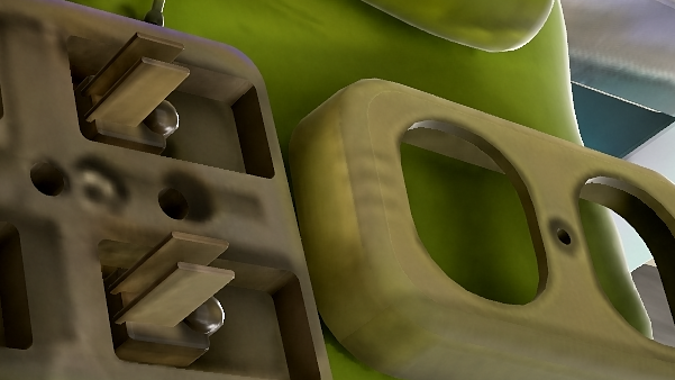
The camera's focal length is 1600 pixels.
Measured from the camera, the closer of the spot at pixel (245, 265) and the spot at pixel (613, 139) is the spot at pixel (245, 265).
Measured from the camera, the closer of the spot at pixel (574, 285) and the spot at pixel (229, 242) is the spot at pixel (229, 242).
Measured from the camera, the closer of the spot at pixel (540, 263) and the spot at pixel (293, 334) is the spot at pixel (293, 334).
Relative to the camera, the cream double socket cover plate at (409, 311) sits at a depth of 22.9 centimetres.
